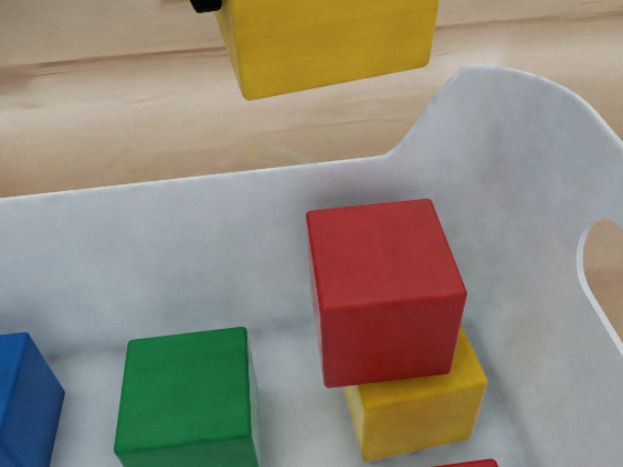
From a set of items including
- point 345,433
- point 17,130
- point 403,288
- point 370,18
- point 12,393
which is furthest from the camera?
point 17,130

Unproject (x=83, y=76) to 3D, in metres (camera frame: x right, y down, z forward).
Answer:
(-0.119, -0.082, 0.310)

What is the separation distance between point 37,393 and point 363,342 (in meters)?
0.088

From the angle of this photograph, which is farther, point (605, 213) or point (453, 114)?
point (453, 114)

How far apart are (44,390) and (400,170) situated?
0.364 feet

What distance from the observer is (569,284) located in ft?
0.442

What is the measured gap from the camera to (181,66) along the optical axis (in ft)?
1.029

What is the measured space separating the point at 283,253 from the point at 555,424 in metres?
0.082

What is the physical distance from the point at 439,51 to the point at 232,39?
0.831 ft

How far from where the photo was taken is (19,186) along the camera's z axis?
0.813 feet

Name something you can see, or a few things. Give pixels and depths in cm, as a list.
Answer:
- yellow cube (426, 415): 14.4 cm
- green cube (199, 413): 13.5 cm
- red cube (359, 277): 12.3 cm

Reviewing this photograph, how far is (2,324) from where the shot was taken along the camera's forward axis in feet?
0.568

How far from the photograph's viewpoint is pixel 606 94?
0.912ft

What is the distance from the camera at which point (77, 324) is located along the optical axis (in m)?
0.177

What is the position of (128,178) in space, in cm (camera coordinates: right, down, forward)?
(-7.6, -2.3, 24.8)

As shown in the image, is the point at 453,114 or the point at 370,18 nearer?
the point at 370,18

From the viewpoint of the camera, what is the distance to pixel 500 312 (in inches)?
6.63

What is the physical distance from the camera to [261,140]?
26.3 cm
